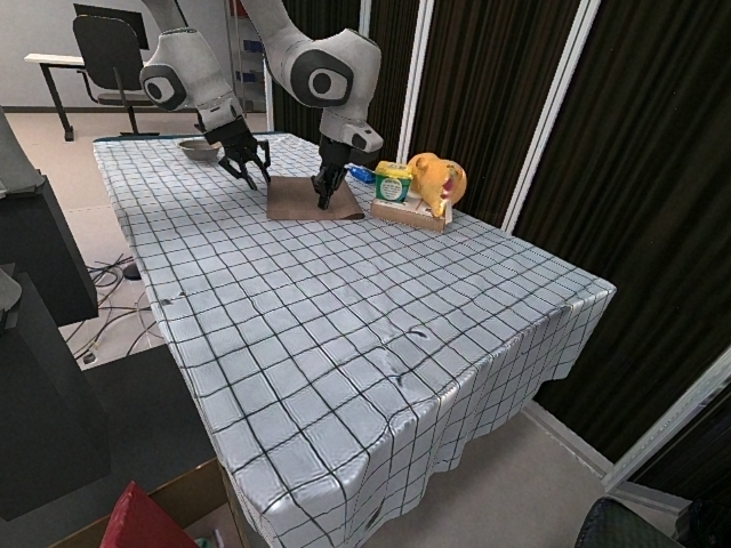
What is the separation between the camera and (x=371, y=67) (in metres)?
0.590

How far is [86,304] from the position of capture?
0.904 metres

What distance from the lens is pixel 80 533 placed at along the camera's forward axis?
0.612m

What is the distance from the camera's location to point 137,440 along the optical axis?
2.865ft

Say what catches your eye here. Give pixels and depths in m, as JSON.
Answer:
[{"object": "green box", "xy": [391, 187], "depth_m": 0.768}, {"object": "yellow plush toy", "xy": [436, 178], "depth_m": 0.704}]

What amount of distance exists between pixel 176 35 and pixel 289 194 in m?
0.374

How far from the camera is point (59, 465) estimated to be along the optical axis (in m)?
0.544

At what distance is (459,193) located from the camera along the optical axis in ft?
2.394

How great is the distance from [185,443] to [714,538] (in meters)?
1.289

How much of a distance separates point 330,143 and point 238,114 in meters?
0.236

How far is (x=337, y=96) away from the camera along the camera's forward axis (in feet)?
1.903

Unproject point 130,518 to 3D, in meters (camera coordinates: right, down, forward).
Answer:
(-0.413, 0.431, 0.581)

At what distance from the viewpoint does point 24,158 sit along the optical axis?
0.736m

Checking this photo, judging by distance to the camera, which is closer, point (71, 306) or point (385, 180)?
point (385, 180)

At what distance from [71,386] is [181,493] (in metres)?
0.358

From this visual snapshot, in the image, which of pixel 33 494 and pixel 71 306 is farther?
pixel 71 306

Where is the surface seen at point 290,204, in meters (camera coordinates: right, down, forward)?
(-0.181, -0.167, 0.798)

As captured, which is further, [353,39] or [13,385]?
[353,39]
